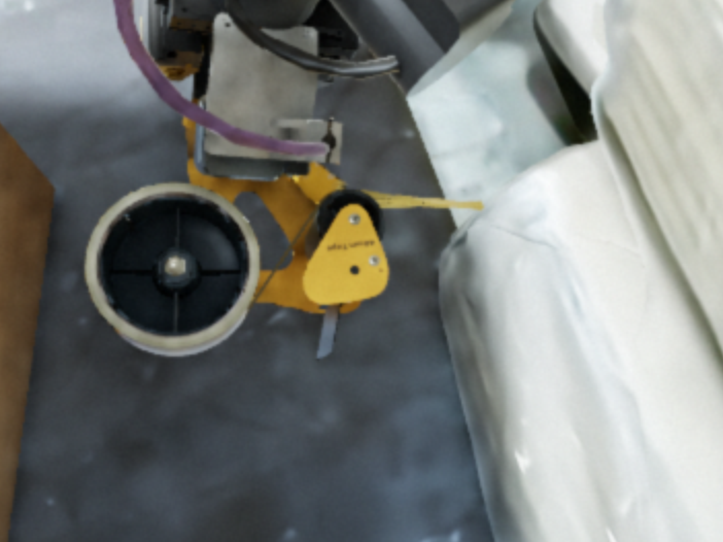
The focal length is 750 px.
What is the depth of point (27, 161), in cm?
43.2
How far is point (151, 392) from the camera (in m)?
0.491
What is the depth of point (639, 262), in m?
0.470
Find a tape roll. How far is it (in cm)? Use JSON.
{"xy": [248, 301], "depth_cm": 39.1}
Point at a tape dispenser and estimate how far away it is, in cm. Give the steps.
Position in the image: (188, 291)
Opposite edges: (99, 266), (247, 266)
Apparent span = 247 - 99 = 148 px
Real span: about 7.6 cm
Distance = focal length * real span / apparent span = 750 * 7.6 / 148 = 38.5 cm
